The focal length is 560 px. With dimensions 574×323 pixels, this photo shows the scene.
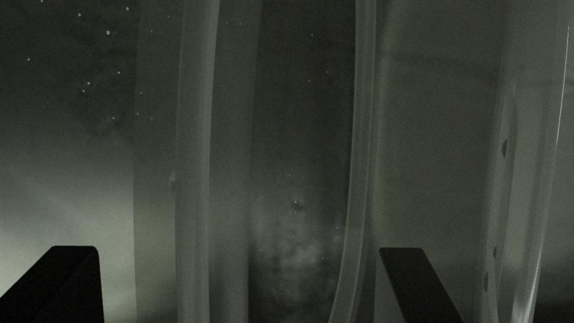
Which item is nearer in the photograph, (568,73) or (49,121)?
(49,121)

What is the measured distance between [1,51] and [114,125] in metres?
0.041

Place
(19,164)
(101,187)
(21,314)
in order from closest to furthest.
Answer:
(21,314), (19,164), (101,187)

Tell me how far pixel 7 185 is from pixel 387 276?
122 mm

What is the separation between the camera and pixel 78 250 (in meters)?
0.084

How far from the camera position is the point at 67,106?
0.546 ft

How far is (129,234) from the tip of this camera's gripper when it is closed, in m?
0.111

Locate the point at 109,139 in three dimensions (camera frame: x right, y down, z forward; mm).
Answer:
(-57, -7, 180)

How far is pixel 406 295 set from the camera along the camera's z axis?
0.071 meters

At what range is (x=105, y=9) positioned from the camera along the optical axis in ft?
0.558

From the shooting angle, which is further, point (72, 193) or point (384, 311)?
point (72, 193)

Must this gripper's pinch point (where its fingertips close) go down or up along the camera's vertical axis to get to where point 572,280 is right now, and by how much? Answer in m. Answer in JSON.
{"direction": "down", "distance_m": 0.020}

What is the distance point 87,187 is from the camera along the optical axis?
0.177 metres

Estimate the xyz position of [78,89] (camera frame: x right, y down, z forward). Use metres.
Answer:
(-0.063, -0.022, 0.168)

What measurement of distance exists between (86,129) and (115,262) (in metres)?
0.048

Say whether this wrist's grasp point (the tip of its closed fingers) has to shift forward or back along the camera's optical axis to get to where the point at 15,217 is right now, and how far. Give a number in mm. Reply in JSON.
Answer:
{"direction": "forward", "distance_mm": 68}

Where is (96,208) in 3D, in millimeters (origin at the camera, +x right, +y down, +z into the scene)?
(-62, 15, 181)

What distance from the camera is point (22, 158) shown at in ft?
0.521

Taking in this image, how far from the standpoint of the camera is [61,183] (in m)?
0.169

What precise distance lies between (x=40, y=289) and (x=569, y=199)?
17.8 centimetres

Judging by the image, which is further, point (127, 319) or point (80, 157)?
point (127, 319)

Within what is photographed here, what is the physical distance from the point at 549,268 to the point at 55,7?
7.36 inches

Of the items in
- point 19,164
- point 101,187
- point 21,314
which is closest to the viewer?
point 21,314

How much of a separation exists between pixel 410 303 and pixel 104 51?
136mm

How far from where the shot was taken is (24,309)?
67mm

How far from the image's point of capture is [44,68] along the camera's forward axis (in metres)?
0.159

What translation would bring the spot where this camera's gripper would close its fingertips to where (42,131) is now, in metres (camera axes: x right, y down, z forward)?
(-0.064, -0.031, 0.070)
